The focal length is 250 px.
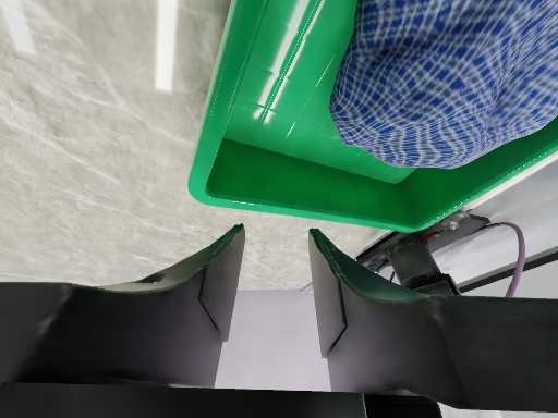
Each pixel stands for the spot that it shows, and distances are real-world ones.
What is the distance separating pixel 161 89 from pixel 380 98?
0.142m

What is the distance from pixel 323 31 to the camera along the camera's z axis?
150mm

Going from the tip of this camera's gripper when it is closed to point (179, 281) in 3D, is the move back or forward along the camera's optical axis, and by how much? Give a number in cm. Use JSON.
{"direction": "back", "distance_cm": 7.1}

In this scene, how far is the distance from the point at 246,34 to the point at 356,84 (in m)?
0.079

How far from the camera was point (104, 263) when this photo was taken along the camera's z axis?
357 mm

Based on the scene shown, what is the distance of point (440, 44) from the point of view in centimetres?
12.3

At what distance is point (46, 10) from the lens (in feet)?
0.419

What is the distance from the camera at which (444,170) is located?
0.817 feet

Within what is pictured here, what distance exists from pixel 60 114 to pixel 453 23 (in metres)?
0.244

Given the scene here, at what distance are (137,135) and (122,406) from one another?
0.209 metres

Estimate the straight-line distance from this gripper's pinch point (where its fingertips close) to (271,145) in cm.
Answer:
9.9

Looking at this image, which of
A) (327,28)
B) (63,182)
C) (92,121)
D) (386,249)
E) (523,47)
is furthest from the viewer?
(386,249)

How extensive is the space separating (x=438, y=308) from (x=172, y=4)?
0.178 m

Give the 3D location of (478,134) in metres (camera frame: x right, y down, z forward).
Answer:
(0.114, -0.042, 0.140)

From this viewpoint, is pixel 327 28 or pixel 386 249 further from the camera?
pixel 386 249

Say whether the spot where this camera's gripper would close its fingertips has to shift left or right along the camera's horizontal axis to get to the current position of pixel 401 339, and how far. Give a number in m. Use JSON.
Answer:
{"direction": "right", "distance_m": 0.022}

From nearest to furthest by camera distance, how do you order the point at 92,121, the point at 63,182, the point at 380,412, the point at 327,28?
the point at 380,412
the point at 327,28
the point at 92,121
the point at 63,182

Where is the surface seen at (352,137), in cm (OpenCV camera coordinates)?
(5.3, -5.2, 17.9)

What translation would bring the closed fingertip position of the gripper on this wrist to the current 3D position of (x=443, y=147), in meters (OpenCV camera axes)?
(0.107, -0.049, 0.015)

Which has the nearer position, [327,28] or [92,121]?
[327,28]

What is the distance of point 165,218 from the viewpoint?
288 mm

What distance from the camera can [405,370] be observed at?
40mm

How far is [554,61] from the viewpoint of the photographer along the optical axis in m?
0.128

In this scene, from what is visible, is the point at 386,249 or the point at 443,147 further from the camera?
the point at 386,249

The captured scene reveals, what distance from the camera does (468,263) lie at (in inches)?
24.34

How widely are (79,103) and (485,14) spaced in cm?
23.5

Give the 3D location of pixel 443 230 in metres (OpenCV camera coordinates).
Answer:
(0.259, 0.034, 0.390)
